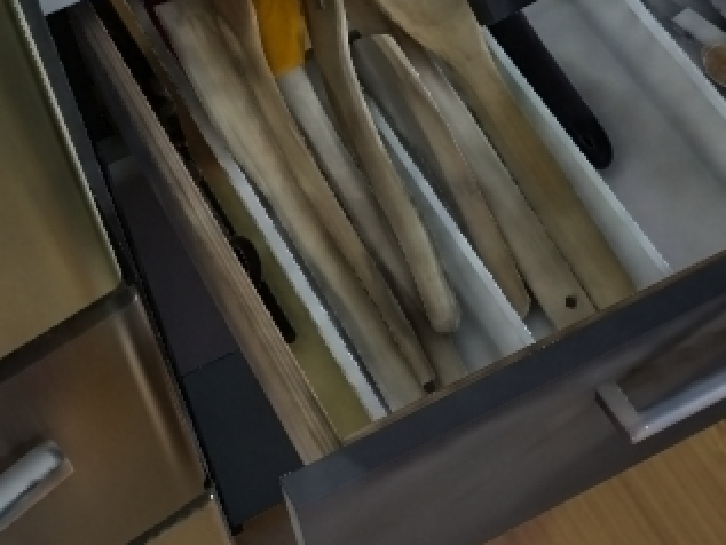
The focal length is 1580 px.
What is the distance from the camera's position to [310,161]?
0.968 m

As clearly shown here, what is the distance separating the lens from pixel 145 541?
103.8 cm

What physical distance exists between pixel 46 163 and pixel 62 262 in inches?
2.86

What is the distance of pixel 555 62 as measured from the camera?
101.5 cm

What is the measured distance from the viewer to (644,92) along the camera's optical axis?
1.033 m

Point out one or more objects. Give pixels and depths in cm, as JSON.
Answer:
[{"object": "yellow-headed spatula", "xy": [298, 95], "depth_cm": 99.3}, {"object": "wooden turner", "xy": [191, 26], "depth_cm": 101.2}]

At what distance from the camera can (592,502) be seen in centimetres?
168.2

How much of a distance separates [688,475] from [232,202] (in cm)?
84.2

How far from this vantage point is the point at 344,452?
30.98 inches

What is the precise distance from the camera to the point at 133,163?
111.8cm

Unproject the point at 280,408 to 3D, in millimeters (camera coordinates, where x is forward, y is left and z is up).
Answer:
(901, 47, -77)

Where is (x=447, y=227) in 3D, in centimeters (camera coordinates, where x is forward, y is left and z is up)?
(93.4, -5.0, 2.6)

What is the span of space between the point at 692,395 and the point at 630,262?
13.6cm

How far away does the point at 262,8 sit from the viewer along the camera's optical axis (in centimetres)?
101.8

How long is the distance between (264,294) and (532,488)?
19.9cm
